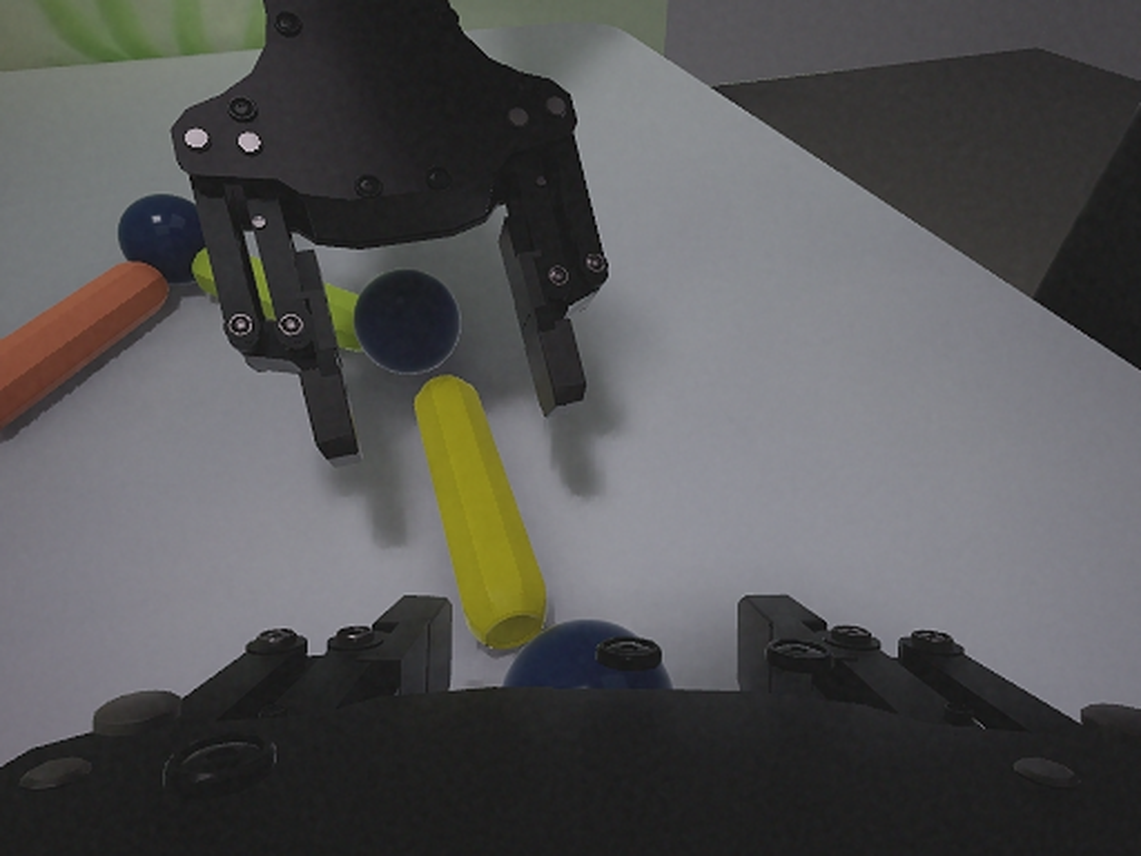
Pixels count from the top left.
the yellow stick near x=520, y=611 real width (m): 0.02
the blue ball near x=406, y=331 → the yellow stick near x=520, y=611 length (m): 0.10
farther from lens, the orange stick near x=116, y=308 or the yellow stick near x=520, y=611: orange stick
lens-to-blue ball near x=406, y=331 distance (m): 0.20
breadth of the blue ball near x=406, y=331 (m): 0.03
